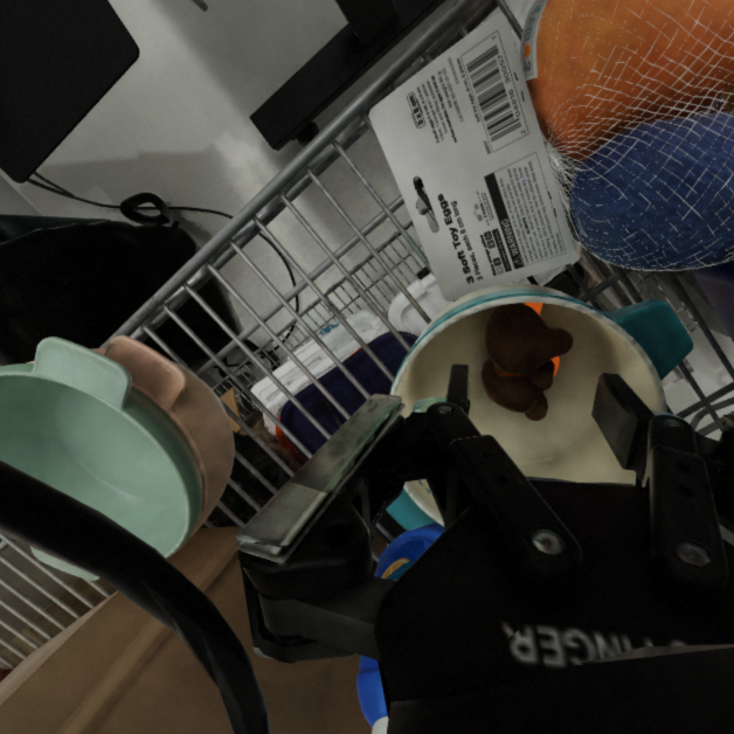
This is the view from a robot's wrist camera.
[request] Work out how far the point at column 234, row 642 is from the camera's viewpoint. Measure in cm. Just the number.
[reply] 7.4
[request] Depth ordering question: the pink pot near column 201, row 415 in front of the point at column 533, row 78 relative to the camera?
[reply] Nope.
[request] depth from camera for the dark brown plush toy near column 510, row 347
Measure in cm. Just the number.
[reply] 16.9
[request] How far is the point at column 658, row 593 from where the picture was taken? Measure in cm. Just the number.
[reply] 5.9
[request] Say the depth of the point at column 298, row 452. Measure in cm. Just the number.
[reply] 76.6
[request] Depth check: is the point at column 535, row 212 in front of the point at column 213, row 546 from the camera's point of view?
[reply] Yep.
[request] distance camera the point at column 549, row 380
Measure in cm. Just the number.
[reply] 16.9
